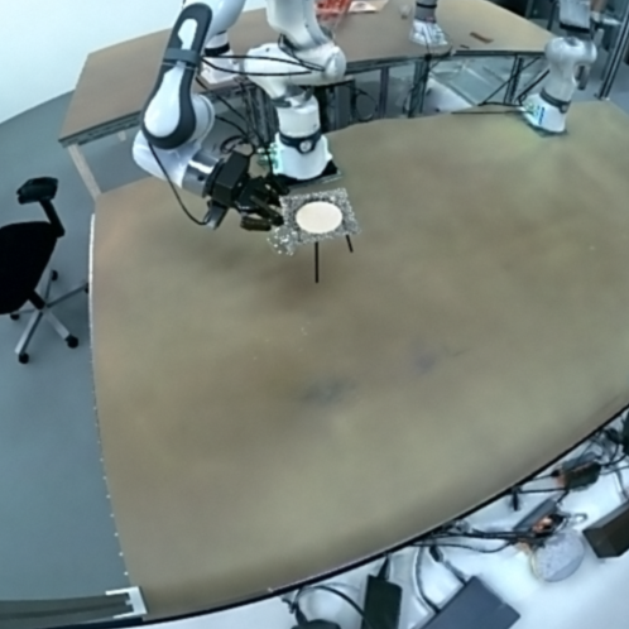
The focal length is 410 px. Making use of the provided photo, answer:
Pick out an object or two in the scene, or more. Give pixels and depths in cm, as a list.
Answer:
- office chair [6,278]: 136.5 cm
- flat dark grey box [469,617]: 53.2 cm
- power adapter [379,595]: 56.0 cm
- wire gauze [315,219]: 69.6 cm

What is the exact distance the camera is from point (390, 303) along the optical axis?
0.903 metres

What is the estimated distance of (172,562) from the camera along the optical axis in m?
0.626

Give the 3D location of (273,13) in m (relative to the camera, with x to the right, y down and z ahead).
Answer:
(-0.101, -0.659, 0.718)

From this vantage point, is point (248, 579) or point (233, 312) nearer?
point (248, 579)

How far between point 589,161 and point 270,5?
4.041 feet

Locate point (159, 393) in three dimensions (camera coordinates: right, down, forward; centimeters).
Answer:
(-32.9, 17.0, 81.1)

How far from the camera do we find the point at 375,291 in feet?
3.030

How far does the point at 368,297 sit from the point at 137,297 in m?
0.566

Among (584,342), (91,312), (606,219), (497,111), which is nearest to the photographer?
(584,342)

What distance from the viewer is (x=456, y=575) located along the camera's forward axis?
0.583 meters

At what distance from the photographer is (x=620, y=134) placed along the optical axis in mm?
1307

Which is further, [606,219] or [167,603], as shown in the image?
[606,219]

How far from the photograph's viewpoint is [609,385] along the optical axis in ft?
2.459

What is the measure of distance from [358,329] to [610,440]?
619 mm

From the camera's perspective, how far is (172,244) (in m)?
1.035

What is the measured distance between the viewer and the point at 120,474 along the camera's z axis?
0.718 m

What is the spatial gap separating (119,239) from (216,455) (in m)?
0.687
